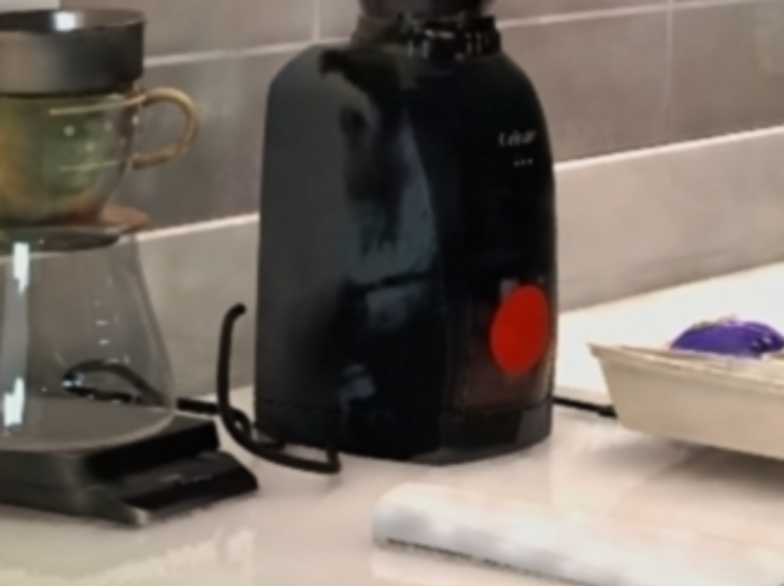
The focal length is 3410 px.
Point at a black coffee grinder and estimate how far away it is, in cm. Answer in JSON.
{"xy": [337, 370], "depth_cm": 192.4}
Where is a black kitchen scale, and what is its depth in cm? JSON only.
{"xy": [120, 475], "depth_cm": 177.9}
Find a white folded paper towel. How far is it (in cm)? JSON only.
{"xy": [432, 515], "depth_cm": 171.9}
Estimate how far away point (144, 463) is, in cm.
179.6
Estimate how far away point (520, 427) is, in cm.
194.6
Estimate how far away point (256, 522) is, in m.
1.76
